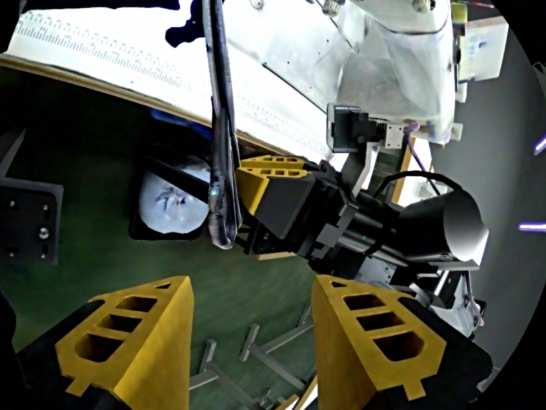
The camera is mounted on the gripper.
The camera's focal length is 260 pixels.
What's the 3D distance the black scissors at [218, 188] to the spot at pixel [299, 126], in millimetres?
318 millimetres
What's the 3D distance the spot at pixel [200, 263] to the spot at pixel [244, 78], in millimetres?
1301 millimetres
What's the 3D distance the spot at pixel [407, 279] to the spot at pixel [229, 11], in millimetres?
376 millimetres
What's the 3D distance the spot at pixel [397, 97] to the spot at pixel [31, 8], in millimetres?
537 millimetres
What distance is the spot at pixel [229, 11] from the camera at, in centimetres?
26.4 centimetres
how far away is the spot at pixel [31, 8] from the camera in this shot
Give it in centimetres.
10.8 centimetres
